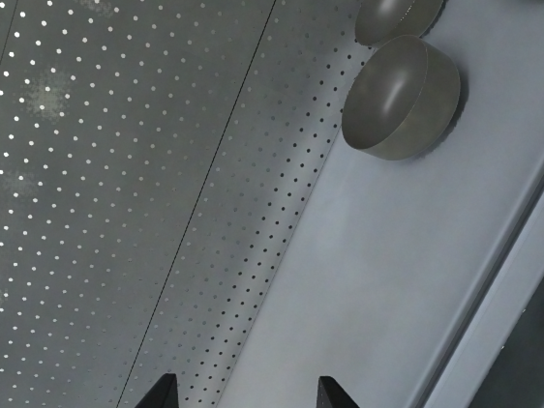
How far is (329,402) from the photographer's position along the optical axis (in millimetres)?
89

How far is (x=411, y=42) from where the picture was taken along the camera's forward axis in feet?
1.578

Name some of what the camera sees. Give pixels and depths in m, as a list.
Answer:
- deep bowl (416, 79): 0.516 m

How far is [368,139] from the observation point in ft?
1.739

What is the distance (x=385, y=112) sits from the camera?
0.542 metres

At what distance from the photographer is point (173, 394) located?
0.096 m

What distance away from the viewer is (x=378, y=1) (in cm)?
61.1

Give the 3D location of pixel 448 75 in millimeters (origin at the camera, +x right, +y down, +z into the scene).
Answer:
(168, -124, 438)

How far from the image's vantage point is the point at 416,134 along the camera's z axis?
17.51 inches

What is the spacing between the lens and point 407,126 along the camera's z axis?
0.435 m

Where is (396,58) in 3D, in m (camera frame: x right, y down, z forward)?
(0.139, -0.168, 0.515)

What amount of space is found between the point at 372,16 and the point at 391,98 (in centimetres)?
15.1
